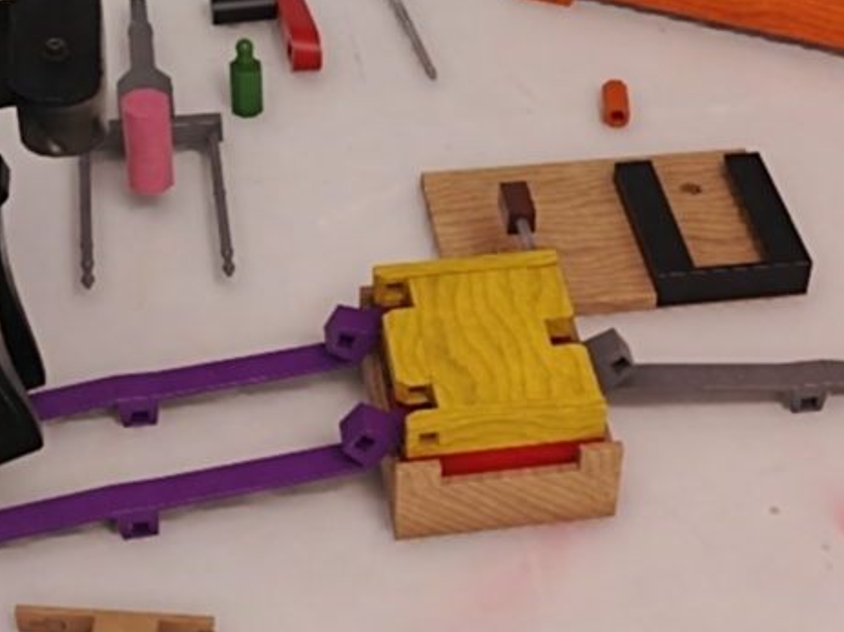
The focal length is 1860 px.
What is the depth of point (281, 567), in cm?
63.0
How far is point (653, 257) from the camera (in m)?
0.739
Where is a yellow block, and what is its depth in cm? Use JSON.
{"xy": [493, 372], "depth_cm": 63.9}
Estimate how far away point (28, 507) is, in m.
0.631
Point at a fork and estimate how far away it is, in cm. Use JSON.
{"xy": [143, 108], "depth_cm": 72.8}
